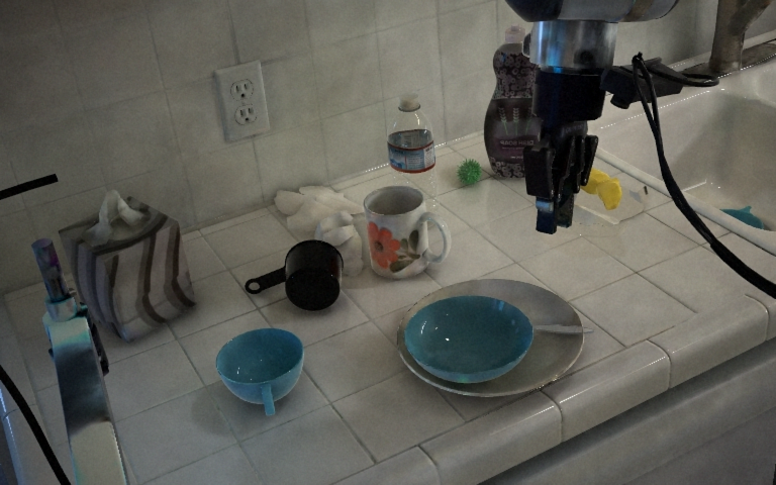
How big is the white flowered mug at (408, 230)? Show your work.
Physical size: about 12.4 cm
Edge pixels: (402, 184), (414, 275)
Size in the image = sqrt((414 - 402)^2 + (275 - 184)^2) = 92 px
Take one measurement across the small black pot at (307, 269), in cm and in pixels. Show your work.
Physical size: about 8.2 cm
Edge pixels: (289, 300), (307, 240)
Size in the image = sqrt((307 - 289)^2 + (300 - 240)^2) = 63 px
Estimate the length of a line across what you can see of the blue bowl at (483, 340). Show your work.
Physical size: about 14.6 cm
Edge pixels: (404, 338), (533, 338)
Size in the image = 533 - 404 = 129 px
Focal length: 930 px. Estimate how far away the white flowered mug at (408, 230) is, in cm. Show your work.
Distance from the camera = focal length * physical size / size in the image = 930 * 12.4 / 92 = 125.3 cm
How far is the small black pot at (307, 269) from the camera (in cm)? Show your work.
Distance from the camera = focal length * physical size / size in the image = 930 * 8.2 / 63 = 121.0 cm
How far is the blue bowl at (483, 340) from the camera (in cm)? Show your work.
Distance from the camera = focal length * physical size / size in the image = 930 * 14.6 / 129 = 105.3 cm
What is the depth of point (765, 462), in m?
1.306
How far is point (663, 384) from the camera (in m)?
1.092
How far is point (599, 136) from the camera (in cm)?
160.4
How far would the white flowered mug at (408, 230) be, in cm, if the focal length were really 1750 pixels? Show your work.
Distance from the camera = focal length * physical size / size in the image = 1750 * 12.4 / 92 = 235.9 cm
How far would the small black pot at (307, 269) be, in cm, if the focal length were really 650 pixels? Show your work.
Distance from the camera = focal length * physical size / size in the image = 650 * 8.2 / 63 = 84.6 cm
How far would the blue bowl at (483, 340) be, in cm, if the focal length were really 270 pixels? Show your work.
Distance from the camera = focal length * physical size / size in the image = 270 * 14.6 / 129 = 30.6 cm
